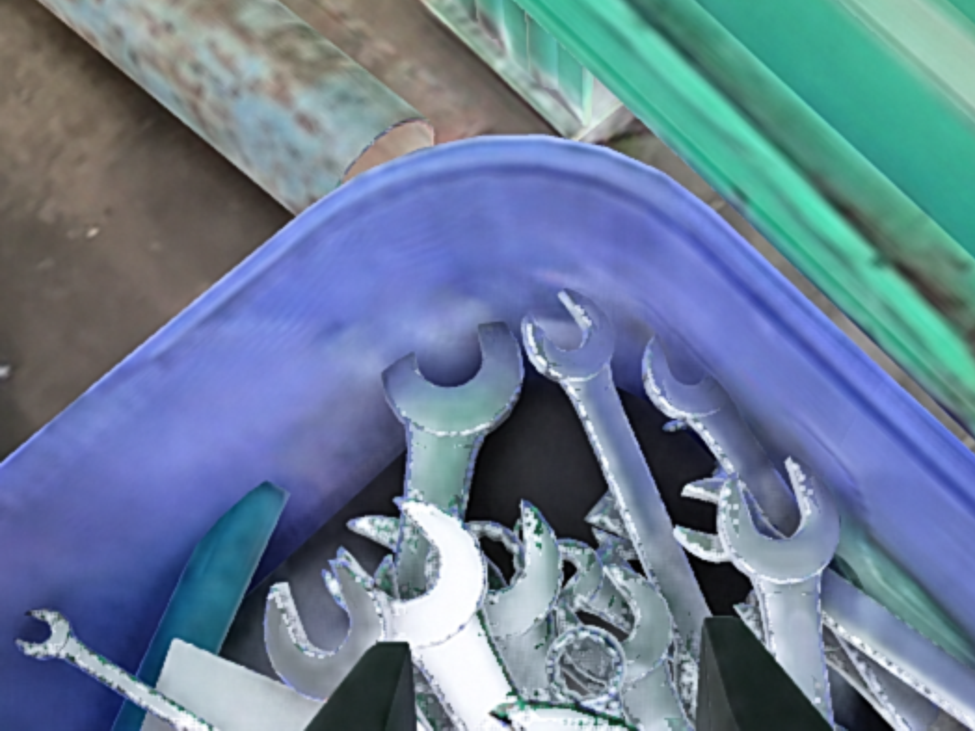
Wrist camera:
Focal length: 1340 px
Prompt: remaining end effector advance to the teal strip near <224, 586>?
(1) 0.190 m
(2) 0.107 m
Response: (1) 0.190 m

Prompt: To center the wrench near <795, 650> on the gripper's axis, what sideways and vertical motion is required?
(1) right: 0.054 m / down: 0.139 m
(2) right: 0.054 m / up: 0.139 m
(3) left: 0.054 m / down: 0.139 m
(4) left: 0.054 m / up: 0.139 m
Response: (1) right: 0.054 m / down: 0.139 m

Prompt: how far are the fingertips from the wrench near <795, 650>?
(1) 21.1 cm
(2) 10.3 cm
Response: (1) 21.1 cm

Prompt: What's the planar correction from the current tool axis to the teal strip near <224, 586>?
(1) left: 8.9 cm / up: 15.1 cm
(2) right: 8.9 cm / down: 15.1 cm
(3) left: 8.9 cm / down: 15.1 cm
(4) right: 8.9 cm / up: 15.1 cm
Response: (3) left: 8.9 cm / down: 15.1 cm

